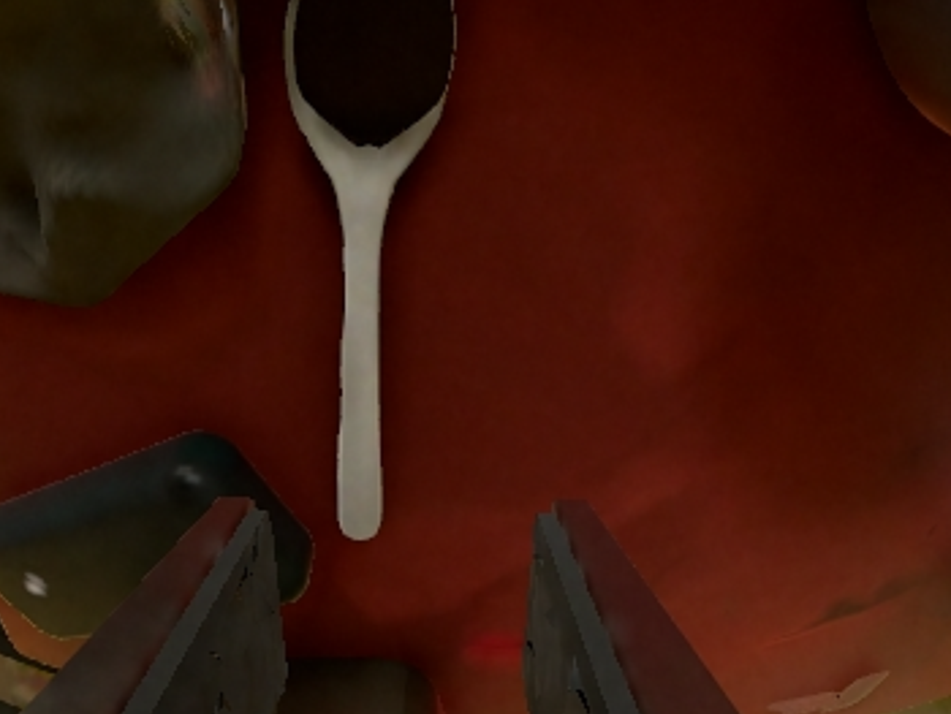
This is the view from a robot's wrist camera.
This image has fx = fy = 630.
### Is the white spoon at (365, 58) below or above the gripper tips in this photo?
above

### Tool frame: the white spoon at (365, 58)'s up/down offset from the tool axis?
7.2cm up

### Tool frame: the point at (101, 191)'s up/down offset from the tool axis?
4.9cm up

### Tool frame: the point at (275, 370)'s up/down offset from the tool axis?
0.9cm up

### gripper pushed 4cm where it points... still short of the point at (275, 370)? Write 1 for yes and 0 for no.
1

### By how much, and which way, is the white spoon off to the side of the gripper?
0.8cm left

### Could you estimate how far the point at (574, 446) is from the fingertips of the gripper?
9.6cm

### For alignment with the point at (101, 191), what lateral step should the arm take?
5.0cm left

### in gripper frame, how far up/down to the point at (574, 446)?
1.2cm down

